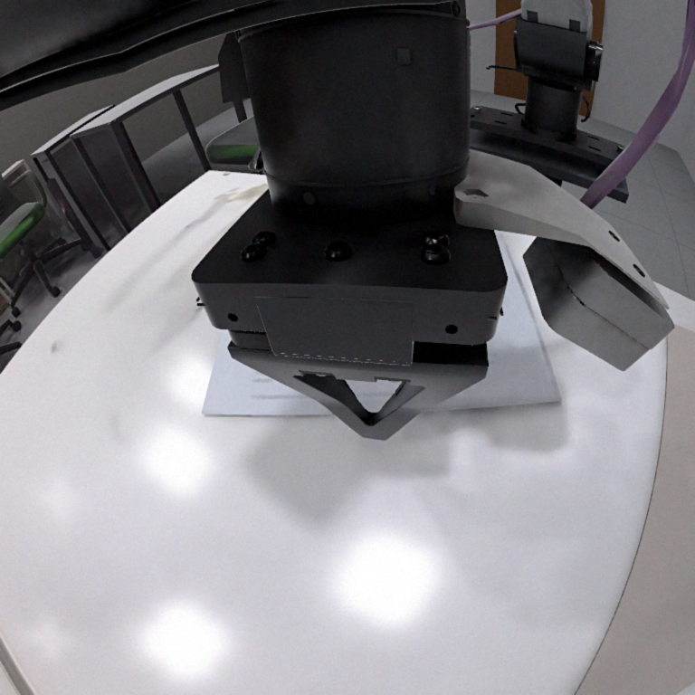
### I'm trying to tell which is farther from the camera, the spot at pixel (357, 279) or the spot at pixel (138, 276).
My answer is the spot at pixel (138, 276).

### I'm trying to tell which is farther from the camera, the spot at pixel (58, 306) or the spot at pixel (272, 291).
My answer is the spot at pixel (58, 306).

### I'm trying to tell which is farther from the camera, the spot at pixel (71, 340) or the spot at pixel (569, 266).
My answer is the spot at pixel (71, 340).

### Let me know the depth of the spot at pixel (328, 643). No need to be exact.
That's 12 centimetres.

